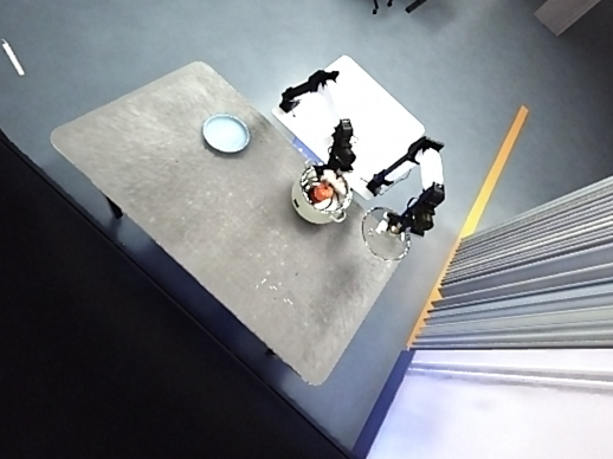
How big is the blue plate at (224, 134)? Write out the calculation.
True size ≈ 19.6 cm
Opposite edges: (203, 133), (248, 133)
Size in the image = 248 - 203 = 45 px
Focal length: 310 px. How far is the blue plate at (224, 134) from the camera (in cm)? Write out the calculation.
Distance = focal length × true size / size in the image = 310 × 19.6 / 45 = 135.0 cm
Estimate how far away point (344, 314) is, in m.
1.284
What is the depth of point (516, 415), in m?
1.218
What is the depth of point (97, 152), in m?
1.176
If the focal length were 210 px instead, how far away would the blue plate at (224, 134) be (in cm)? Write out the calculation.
Distance = focal length × true size / size in the image = 210 × 19.6 / 45 = 91.5 cm
